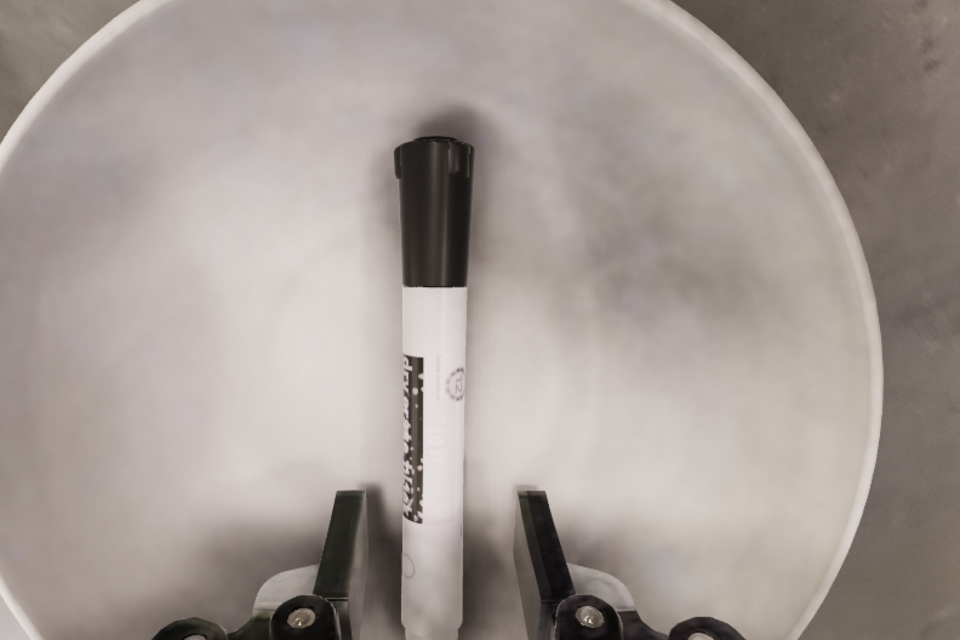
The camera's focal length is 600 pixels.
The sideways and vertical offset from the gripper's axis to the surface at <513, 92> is 0.015 m right and 0.100 m up.
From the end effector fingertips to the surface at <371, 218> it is 0.080 m.
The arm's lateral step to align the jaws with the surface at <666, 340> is 0.057 m right.
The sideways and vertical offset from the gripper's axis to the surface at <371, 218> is 0.018 m left and 0.071 m up.
